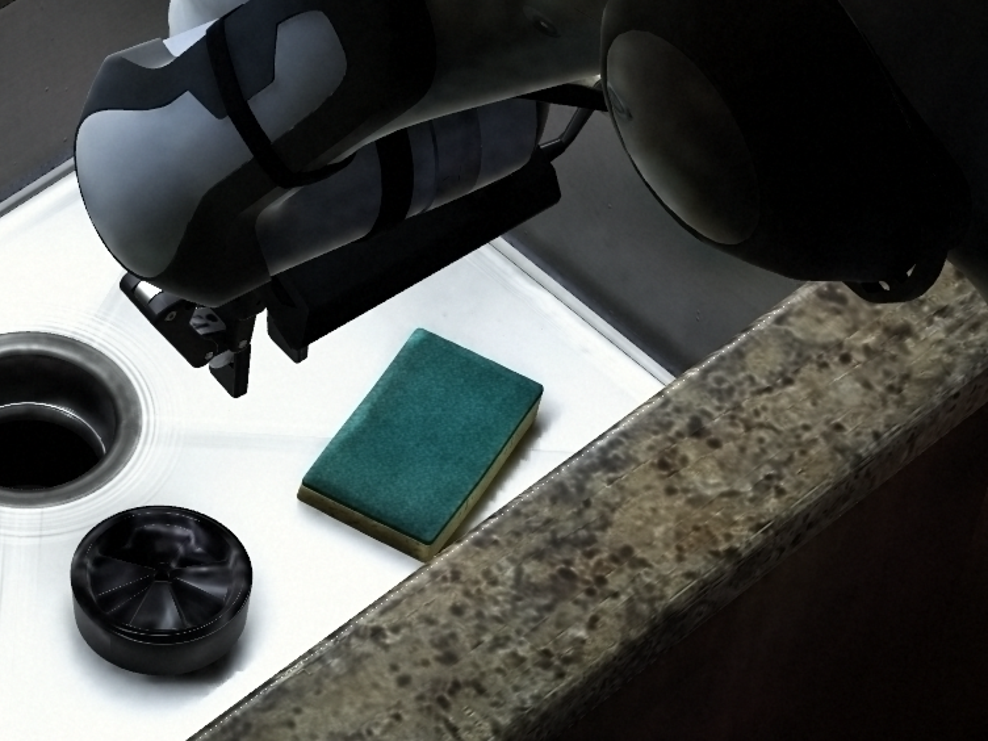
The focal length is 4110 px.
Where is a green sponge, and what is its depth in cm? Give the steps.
Pixel: (448, 457)
Endpoints: (362, 400), (486, 489)
Apparent size = sqrt((486 - 362)^2 + (489 - 400)^2) = 153 px
True size ≈ 7.8 cm
Depth = focal length * true size / apparent size = 4110 * 7.8 / 153 = 209.5 cm
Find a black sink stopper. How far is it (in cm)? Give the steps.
Pixel: (199, 635)
Endpoints: (72, 590), (250, 590)
Apparent size = 250 - 72 = 178 px
True size ≈ 8.5 cm
Depth = focal length * true size / apparent size = 4110 * 8.5 / 178 = 196.3 cm
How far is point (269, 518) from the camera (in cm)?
202.4
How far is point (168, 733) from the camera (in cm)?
193.5
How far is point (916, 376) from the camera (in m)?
1.89
